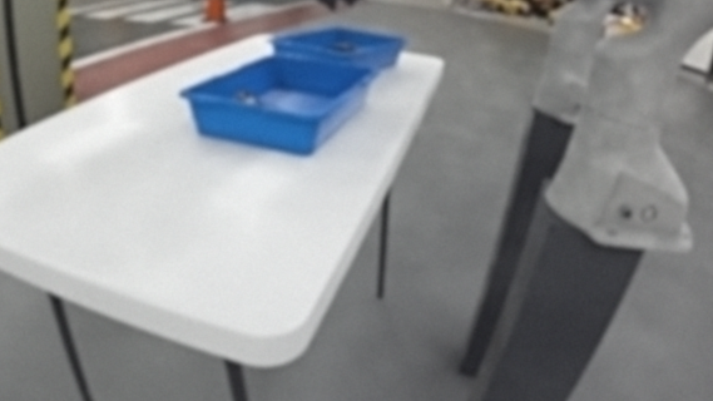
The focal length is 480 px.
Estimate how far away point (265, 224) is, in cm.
51.9
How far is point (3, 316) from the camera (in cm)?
133.5
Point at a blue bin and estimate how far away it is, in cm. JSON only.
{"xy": [275, 79], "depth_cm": 95.8}
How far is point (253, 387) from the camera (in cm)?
125.9
